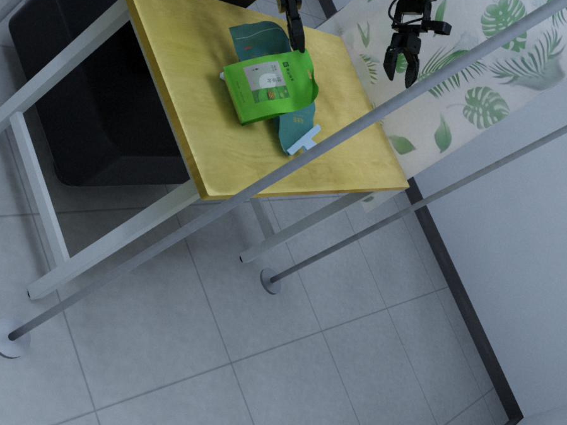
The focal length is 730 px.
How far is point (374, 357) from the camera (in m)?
3.243
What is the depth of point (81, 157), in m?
2.117
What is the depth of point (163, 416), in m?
2.193
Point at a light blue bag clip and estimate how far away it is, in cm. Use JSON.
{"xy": [306, 140], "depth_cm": 198.6}
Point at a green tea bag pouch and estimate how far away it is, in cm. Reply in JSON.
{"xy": [291, 86], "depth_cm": 186.3}
